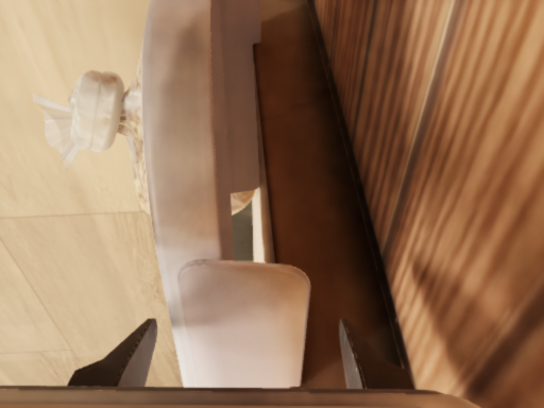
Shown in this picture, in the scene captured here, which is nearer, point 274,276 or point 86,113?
point 274,276

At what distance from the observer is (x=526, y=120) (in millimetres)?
97

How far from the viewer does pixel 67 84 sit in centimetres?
66.1

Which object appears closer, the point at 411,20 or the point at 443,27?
the point at 443,27

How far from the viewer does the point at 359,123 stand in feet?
0.759

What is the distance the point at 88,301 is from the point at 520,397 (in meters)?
1.050

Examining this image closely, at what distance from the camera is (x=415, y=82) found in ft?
0.511

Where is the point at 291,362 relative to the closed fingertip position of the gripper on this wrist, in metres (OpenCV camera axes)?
(0.014, 0.014, 0.006)

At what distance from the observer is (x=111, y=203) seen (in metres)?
0.835

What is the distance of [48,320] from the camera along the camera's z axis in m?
1.097

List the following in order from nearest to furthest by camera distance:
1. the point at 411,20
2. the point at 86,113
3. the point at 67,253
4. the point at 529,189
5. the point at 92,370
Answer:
the point at 529,189, the point at 92,370, the point at 411,20, the point at 86,113, the point at 67,253

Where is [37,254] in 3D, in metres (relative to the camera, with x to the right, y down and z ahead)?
(-0.421, 0.091, 0.924)

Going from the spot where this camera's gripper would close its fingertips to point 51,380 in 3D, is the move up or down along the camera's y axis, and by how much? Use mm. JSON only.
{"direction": "down", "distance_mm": 419}

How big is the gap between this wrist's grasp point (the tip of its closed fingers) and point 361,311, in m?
0.054

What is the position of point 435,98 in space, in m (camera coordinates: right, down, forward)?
(0.045, -0.029, 0.141)

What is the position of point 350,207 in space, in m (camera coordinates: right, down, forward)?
(0.035, 0.002, 0.230)

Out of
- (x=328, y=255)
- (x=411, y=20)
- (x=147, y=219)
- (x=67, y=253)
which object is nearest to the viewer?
(x=411, y=20)

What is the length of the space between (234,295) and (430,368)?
6.5 centimetres

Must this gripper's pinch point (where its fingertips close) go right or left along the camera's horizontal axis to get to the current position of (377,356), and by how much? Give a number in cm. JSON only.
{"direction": "right", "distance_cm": 3.4}

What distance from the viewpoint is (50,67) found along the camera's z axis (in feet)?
2.103

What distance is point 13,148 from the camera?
0.735 m

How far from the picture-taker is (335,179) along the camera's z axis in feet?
0.794

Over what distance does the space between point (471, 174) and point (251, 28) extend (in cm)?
22.3

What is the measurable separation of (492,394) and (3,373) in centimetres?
141.2

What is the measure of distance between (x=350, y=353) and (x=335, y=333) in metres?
0.053

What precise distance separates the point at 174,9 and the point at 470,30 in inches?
3.00

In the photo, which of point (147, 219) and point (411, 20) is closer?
point (411, 20)
